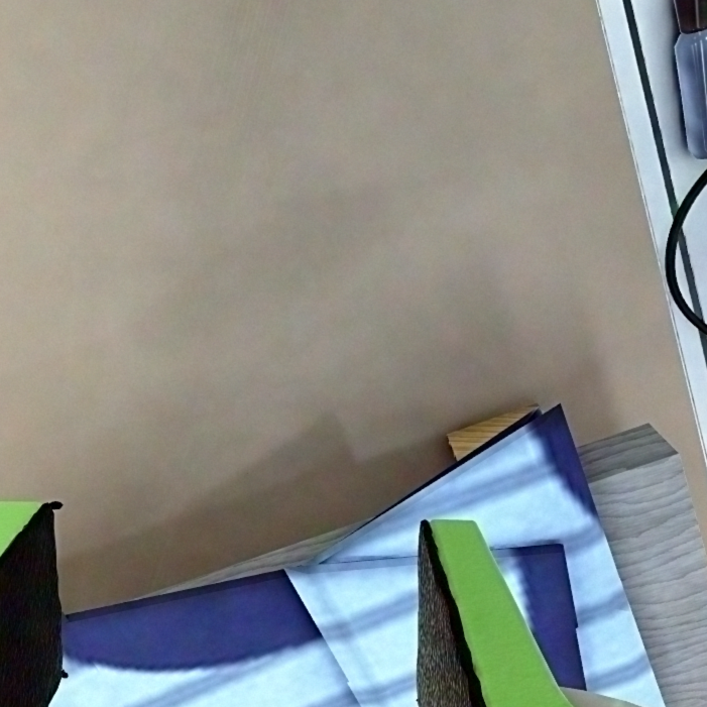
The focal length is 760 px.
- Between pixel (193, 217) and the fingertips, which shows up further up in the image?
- Pixel (193, 217).
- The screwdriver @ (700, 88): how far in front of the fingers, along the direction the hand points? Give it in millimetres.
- 322 mm.
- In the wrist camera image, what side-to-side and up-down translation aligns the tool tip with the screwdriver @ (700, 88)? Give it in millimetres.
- Right: 215 mm / up: 123 mm.
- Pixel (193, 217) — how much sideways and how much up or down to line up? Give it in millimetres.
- Left: 36 mm / up: 52 mm.
